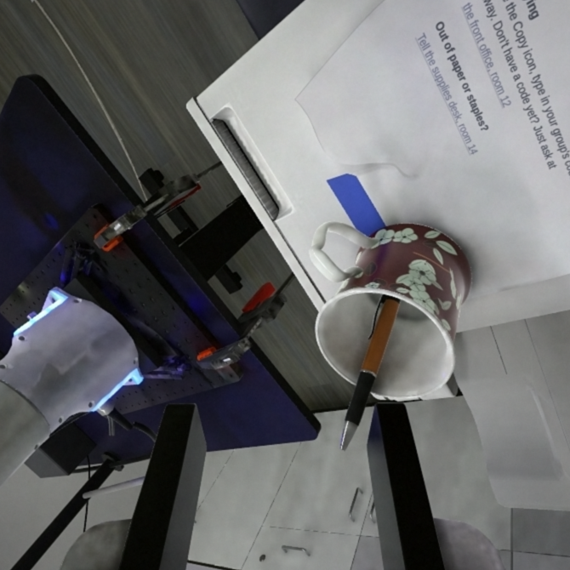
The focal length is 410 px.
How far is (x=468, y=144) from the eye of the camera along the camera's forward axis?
26.8cm

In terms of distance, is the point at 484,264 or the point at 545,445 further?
the point at 545,445

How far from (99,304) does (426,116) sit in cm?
48.6

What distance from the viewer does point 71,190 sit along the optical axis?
54.2 cm

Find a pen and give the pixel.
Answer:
(378,338)

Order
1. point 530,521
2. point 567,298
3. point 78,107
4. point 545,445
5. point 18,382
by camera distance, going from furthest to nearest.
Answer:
1. point 78,107
2. point 530,521
3. point 18,382
4. point 545,445
5. point 567,298

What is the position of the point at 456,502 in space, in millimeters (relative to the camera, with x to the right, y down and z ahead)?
(509, 645, 1225)

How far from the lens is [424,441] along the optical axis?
148.1 cm

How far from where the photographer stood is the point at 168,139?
5.258ft

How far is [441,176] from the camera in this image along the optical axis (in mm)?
286

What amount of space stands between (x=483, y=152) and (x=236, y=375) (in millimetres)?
437

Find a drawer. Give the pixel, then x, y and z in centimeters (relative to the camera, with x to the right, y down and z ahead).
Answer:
(322,567), at (11.6, 88.1, 130.2)

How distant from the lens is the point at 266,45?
0.948 ft

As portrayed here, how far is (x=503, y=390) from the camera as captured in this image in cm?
42.8

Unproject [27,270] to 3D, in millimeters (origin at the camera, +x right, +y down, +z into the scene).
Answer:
(-431, -25, 704)

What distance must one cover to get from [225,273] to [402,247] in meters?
1.514

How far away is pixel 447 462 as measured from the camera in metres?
1.354

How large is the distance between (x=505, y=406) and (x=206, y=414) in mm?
475

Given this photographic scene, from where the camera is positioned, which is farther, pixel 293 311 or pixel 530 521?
pixel 293 311

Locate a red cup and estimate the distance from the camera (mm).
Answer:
(426, 335), 323 mm
